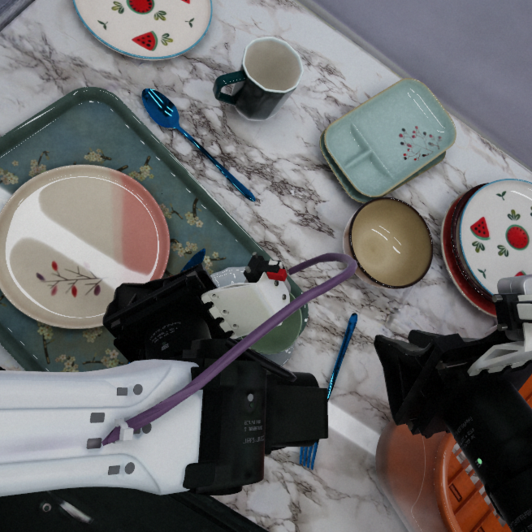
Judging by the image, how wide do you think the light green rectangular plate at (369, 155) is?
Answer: About 13.6 centimetres.
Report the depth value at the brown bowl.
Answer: About 73.3 centimetres.
